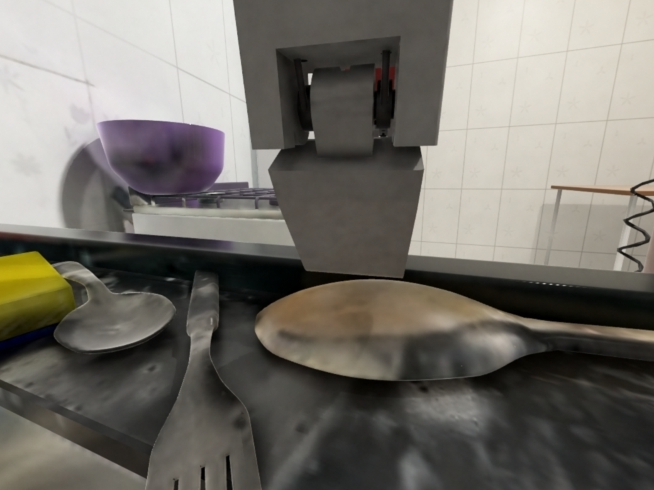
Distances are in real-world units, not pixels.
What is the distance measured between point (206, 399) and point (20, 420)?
74 mm

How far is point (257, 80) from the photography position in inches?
1.80

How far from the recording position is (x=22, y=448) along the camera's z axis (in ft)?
0.311

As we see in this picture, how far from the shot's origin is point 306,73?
6.1cm

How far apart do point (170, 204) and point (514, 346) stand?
0.818 meters

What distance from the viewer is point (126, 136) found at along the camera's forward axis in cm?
55.4

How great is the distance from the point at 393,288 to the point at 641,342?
89 millimetres

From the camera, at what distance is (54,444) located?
8.7cm

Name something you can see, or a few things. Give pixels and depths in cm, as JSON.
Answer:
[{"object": "large spoon", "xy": [384, 341], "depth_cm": 9.1}, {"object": "purple plastic bowl", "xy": [170, 157], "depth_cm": 58.9}, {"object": "metal fork", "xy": [215, 431], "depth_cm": 7.1}, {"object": "metal spoon", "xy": [117, 330], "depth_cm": 12.0}]

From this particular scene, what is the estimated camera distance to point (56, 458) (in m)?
0.088

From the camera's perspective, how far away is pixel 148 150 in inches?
22.41

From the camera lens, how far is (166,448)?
0.220ft

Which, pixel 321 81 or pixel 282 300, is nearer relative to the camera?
pixel 321 81

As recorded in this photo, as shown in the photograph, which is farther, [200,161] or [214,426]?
[200,161]

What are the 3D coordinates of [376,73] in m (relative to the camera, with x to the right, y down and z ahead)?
(0.022, -0.076, 0.109)

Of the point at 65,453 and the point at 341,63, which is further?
the point at 65,453

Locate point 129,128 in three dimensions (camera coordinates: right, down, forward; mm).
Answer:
(-435, -258, 548)

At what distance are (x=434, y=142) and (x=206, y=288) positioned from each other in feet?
0.440
